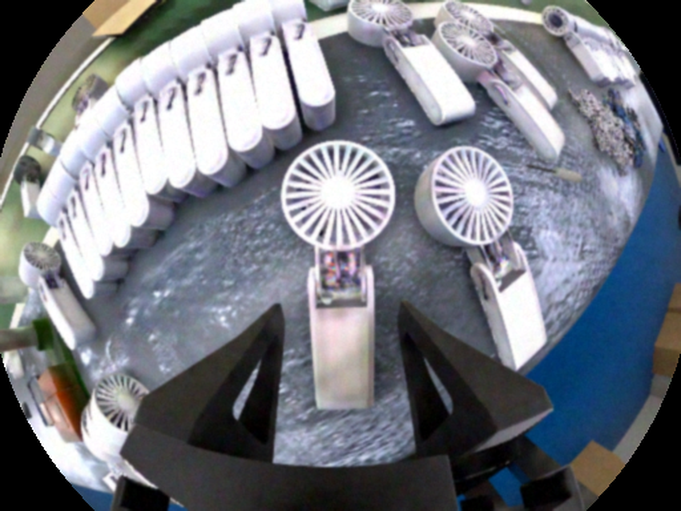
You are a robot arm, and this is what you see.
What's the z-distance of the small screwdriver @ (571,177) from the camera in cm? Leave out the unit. 16.4
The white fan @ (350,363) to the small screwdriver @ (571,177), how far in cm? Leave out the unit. 27.8
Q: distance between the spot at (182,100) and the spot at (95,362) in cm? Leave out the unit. 29.8
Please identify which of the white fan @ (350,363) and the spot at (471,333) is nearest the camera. white fan @ (350,363)
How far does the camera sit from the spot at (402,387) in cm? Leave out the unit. 16.2
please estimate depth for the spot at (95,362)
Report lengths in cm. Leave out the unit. 16.1
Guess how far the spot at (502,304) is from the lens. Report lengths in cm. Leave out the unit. 13.7
